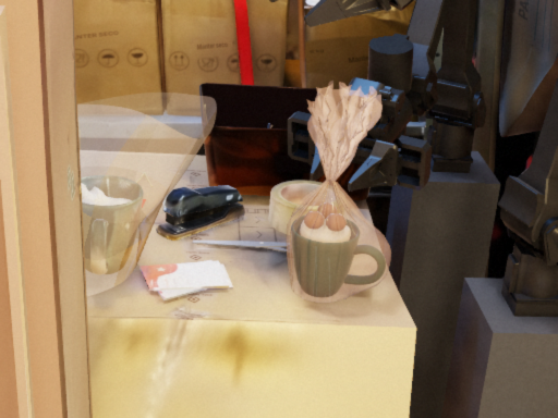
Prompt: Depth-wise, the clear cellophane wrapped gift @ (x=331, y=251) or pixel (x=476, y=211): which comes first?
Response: The clear cellophane wrapped gift @ (x=331, y=251).

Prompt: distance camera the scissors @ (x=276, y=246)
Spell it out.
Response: One hundred forty-eight centimetres.

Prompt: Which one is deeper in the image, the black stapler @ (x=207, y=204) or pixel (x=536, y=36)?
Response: Pixel (x=536, y=36).

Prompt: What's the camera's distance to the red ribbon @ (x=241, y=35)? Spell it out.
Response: Two hundred four centimetres.

